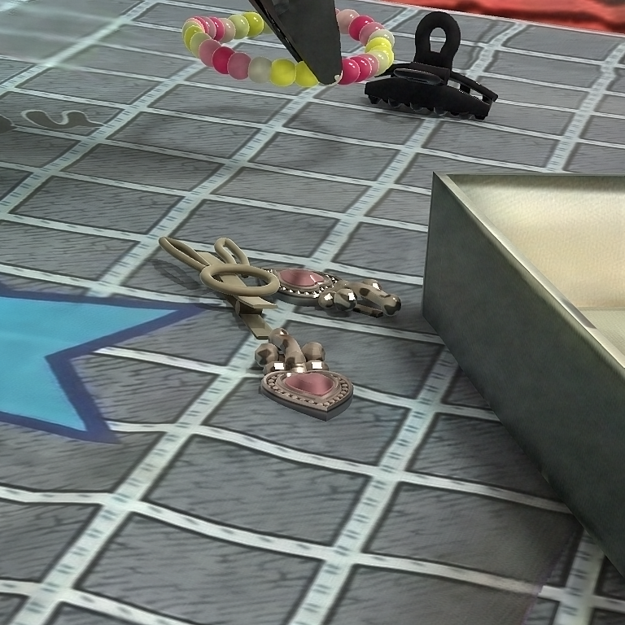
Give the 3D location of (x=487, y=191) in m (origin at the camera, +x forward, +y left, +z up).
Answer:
(0.527, -0.040, 0.028)

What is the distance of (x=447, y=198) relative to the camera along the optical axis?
512 millimetres

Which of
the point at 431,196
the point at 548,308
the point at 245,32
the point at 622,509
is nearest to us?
the point at 622,509

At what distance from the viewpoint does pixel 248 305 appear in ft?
1.689

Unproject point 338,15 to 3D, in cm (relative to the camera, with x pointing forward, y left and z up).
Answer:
(67.4, -0.8, 8.8)

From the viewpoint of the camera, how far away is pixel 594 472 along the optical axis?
0.424 m

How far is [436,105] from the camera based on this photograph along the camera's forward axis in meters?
0.704

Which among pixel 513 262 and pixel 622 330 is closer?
pixel 513 262

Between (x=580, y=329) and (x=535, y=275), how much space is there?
0.028m

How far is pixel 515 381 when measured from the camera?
18.35 inches

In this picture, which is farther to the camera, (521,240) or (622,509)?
(521,240)

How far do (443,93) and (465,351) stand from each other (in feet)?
0.708

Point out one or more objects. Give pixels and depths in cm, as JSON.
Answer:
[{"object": "beige hair clip", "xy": [239, 299], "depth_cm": 52.1}, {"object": "pink yellow bead bracelet", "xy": [363, 65], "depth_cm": 63.2}, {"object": "pink heart jewelry", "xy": [298, 380], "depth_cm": 47.6}]

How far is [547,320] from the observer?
44.6 centimetres

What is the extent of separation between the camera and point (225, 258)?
21.56 inches

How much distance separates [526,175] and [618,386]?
0.126 metres

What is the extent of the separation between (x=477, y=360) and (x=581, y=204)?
62mm

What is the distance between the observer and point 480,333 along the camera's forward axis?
489 mm
